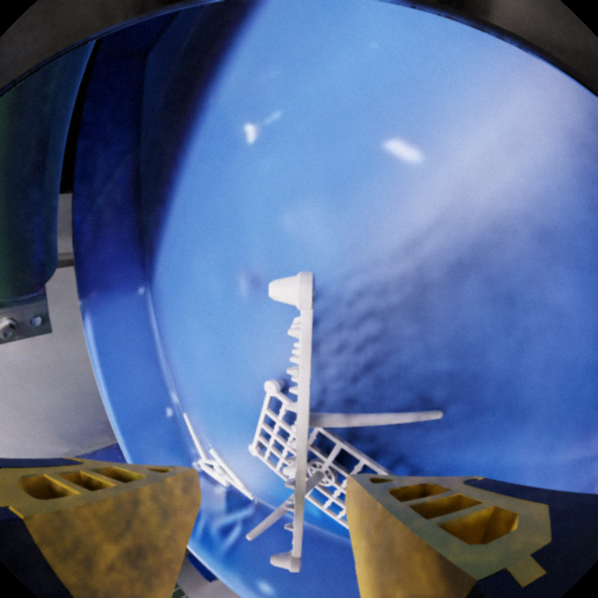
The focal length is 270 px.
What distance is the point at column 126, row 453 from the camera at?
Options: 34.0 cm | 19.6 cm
19.6 cm
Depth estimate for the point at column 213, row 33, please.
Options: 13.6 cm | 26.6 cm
13.6 cm
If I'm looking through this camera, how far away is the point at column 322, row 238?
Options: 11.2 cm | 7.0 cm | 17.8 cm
11.2 cm
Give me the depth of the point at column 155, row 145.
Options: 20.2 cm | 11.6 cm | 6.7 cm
20.2 cm
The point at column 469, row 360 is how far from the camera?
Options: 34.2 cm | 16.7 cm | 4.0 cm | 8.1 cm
8.1 cm
